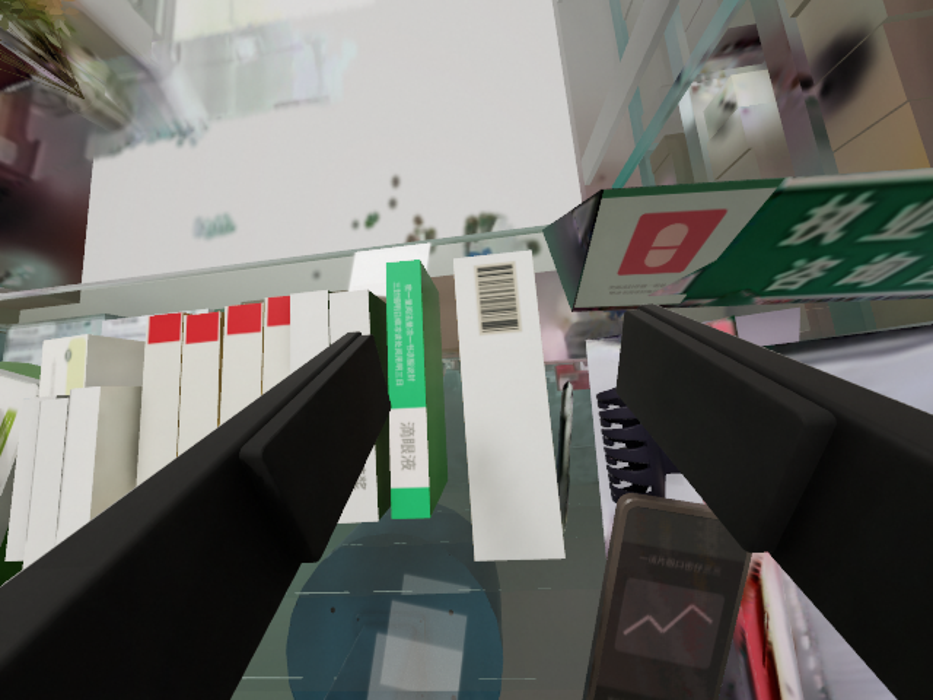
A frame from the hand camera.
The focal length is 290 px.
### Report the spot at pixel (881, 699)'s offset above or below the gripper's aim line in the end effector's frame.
Down by 227 millimetres.

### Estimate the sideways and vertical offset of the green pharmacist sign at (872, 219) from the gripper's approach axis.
Right by 196 millimetres and up by 35 millimetres.

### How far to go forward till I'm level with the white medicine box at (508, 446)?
Approx. 30 millimetres.

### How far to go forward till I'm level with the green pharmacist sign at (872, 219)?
Approx. 103 millimetres.

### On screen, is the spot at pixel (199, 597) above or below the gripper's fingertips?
Below.

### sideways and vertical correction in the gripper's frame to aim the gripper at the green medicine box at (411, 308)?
Left by 44 millimetres and down by 14 millimetres.

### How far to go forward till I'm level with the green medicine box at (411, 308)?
Approx. 99 millimetres.

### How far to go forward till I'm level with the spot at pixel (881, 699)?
Approx. 17 millimetres.

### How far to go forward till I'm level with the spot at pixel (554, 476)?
Approx. 23 millimetres.

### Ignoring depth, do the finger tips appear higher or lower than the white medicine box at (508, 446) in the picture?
Higher.

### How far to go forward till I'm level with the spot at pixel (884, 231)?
Approx. 108 millimetres.

